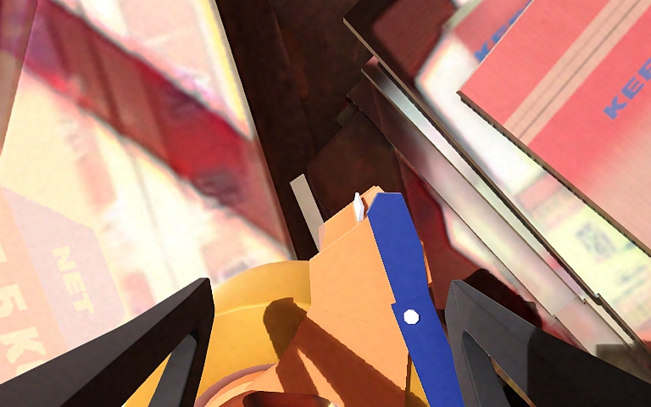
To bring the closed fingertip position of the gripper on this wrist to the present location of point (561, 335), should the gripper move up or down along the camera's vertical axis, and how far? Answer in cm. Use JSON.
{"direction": "down", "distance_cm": 9.0}

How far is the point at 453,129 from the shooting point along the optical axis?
25.8cm

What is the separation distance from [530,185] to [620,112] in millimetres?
66

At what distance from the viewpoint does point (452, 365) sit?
0.135 m

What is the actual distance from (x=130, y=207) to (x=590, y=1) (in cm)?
28.9

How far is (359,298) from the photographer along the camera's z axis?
13.3cm

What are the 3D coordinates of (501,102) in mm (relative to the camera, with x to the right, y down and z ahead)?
(110, -63, 240)

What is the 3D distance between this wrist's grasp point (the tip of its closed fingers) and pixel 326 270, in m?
0.016

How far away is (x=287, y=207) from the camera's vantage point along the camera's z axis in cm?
20.8

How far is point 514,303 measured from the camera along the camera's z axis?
34.4cm

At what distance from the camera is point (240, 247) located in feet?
0.642

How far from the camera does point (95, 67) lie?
0.187m

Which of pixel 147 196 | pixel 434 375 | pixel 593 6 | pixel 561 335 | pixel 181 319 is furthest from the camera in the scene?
pixel 561 335

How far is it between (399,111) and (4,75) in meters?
0.250

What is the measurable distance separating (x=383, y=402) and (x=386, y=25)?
8.71 inches

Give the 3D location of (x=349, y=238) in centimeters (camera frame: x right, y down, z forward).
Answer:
(0.8, 1.2, 13.1)

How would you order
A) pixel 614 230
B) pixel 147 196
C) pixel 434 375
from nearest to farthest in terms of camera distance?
pixel 434 375 → pixel 147 196 → pixel 614 230

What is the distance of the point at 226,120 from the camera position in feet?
0.613

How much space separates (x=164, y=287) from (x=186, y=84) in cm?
10.4

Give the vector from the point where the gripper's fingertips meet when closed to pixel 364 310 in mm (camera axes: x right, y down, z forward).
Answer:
(12, 10, 17)

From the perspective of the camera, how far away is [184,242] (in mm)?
197

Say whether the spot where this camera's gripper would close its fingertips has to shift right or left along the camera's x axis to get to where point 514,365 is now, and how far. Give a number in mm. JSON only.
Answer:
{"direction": "right", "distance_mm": 36}

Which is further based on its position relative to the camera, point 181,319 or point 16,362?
point 16,362

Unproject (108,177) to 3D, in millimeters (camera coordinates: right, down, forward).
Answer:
(-110, -13, 195)

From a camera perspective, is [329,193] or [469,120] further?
[329,193]

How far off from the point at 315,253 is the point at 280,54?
222 mm
